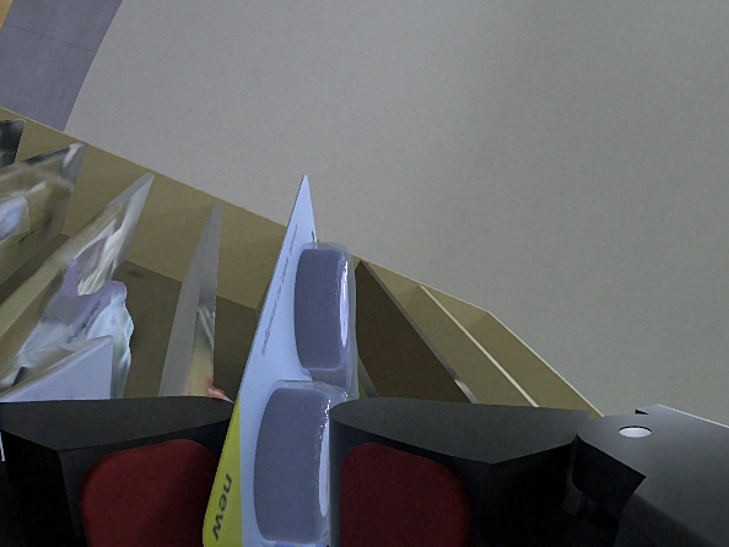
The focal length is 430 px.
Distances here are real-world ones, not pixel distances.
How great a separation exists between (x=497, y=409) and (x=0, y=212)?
2.491 feet

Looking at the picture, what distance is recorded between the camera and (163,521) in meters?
0.065

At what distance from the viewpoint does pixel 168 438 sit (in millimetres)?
71

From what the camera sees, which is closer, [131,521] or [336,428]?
[131,521]

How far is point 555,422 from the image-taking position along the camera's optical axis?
76mm

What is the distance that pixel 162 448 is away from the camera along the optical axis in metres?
0.067

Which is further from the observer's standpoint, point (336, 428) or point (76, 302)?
point (76, 302)

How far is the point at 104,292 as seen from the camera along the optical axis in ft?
1.462

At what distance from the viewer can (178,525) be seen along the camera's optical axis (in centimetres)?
6.8

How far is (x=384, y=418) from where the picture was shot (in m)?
0.087

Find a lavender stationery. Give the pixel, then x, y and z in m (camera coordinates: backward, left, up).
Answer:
[69, 280], at (-0.489, 0.400, -0.015)

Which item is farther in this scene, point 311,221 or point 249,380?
point 311,221

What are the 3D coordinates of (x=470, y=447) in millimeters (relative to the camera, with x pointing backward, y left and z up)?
(-68, -18, -30)

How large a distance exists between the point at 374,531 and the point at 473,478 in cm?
2.5

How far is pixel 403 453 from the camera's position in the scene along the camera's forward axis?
0.233 feet

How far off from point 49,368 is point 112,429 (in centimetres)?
27.6

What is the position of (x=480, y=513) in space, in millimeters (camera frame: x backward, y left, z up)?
(-60, -19, -38)

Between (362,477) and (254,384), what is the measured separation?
3.1 cm
